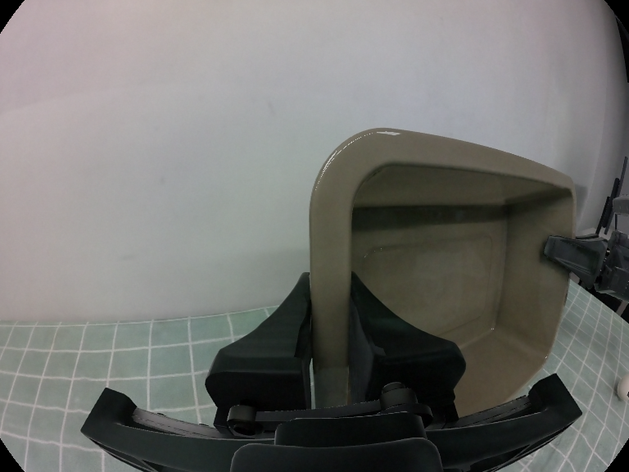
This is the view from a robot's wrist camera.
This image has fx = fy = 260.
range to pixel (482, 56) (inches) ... 10.5
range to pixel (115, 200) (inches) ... 7.6
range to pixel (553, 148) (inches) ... 18.2
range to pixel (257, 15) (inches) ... 6.6
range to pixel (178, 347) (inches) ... 9.1
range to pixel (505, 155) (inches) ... 4.5
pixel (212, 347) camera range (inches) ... 9.5
